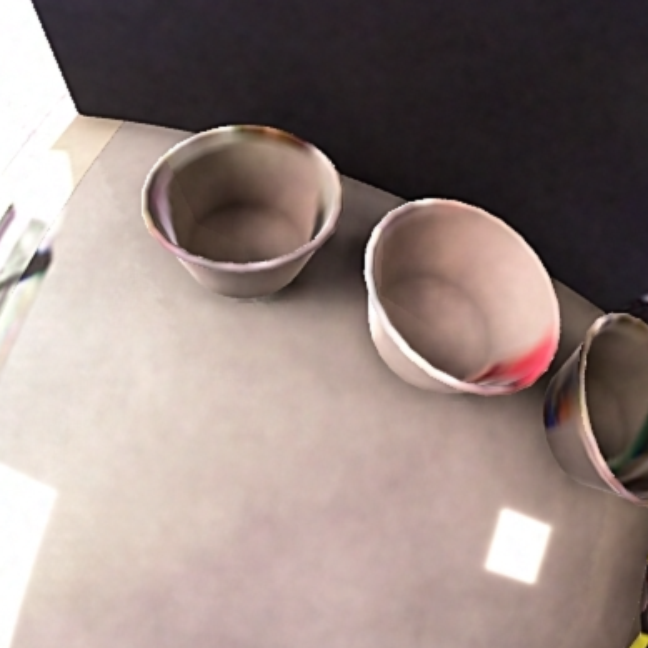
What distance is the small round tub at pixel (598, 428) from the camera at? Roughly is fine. 21 cm
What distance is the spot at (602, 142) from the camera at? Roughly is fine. 16 cm
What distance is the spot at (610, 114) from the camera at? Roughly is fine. 15 cm
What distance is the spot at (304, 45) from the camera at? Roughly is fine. 18 cm
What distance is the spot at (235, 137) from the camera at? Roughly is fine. 20 cm
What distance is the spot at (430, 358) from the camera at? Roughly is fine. 21 cm
